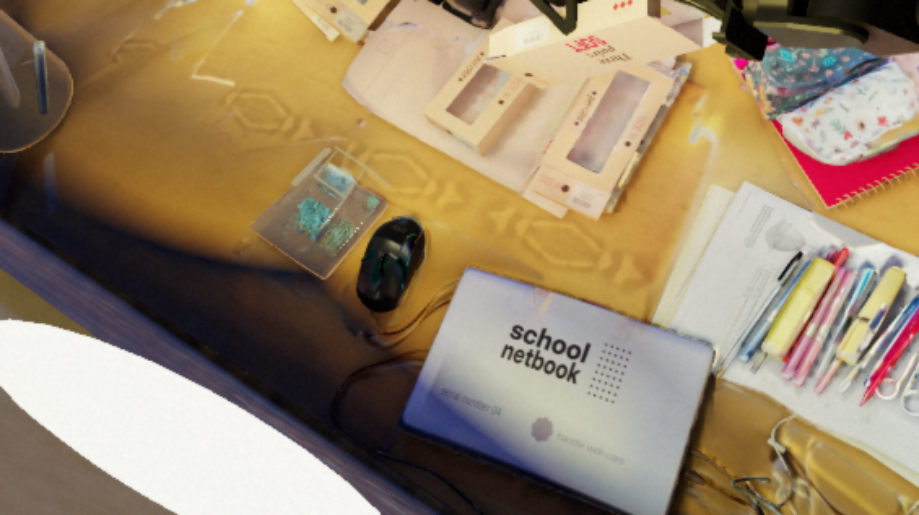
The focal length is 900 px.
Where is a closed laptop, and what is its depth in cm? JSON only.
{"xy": [618, 421], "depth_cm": 94.9}
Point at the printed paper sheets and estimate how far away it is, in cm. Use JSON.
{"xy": [766, 242], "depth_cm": 102.6}
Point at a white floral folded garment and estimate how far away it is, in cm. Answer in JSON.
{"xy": [864, 103], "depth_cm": 97.6}
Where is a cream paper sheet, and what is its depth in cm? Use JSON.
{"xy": [708, 220], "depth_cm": 105.9}
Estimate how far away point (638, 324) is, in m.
1.000
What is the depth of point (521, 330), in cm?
102.5
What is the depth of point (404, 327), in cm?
108.1
